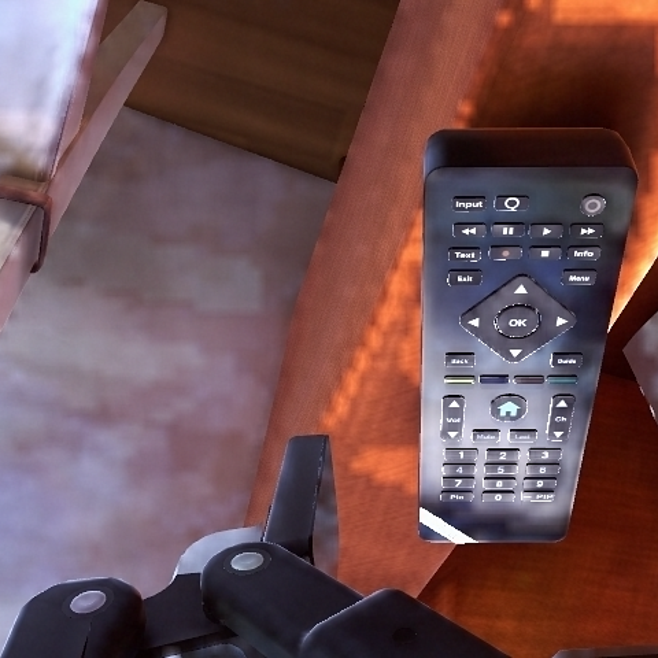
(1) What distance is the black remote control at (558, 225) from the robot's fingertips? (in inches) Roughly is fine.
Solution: 3 inches
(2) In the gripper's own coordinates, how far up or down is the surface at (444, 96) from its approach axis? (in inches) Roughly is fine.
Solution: 2 inches up
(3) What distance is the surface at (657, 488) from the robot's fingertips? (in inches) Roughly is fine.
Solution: 14 inches
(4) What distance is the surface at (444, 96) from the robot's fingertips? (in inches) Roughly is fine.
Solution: 6 inches
